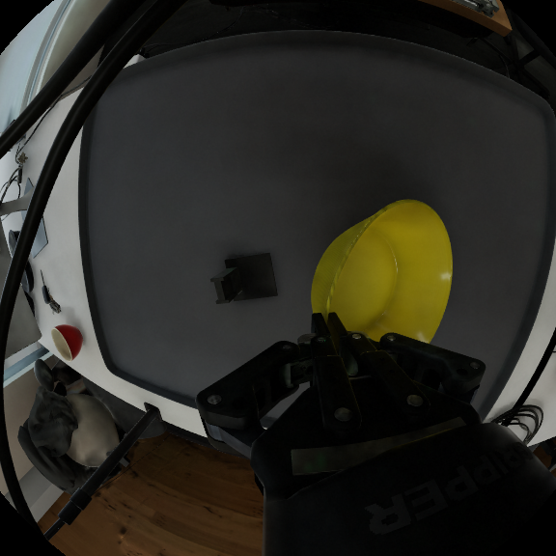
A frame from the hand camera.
point 363,108 distance from lens: 23.0 cm
the small black stand located at 239,272 distance to camera: 31.4 cm
farther from camera (the coiled black cable located at 505,414 vs the red cup located at 71,347): the red cup
closest between point 120,193 and point 488,266: point 488,266
camera range to point 204,499: 114.8 cm
closest between point 326,146 and point 244,310: point 326,146
